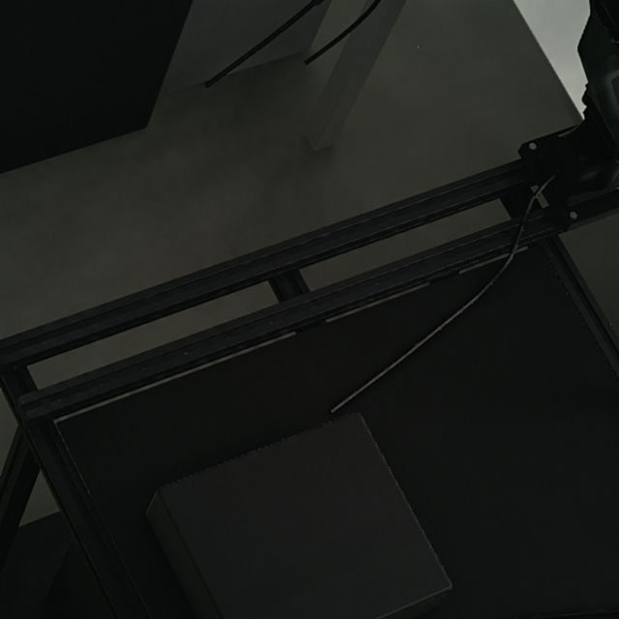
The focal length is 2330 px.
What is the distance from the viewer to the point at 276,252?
9.071 ft

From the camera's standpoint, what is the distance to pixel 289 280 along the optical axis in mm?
2791

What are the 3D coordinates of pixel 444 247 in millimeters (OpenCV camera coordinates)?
(164, -76, 2825)

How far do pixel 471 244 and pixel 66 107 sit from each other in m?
0.885

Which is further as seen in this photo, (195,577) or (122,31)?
(122,31)

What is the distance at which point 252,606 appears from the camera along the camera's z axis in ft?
8.202

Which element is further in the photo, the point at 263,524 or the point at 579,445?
the point at 579,445

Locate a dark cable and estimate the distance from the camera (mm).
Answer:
[456,313], 2807 mm

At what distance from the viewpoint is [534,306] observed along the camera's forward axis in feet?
9.343

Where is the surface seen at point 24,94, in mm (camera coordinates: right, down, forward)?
(-414, -313, 3387)

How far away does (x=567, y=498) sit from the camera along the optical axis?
8.981 feet

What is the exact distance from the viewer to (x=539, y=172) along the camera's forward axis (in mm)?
2888

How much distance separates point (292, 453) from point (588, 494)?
38.4 cm

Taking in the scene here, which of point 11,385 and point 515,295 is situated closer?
point 11,385

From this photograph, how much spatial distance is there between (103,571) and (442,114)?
150.1 cm

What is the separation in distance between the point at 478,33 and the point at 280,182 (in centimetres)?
48.5

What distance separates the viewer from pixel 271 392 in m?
2.703

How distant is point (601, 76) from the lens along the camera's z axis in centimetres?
259.3

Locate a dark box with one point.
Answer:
(291, 503)
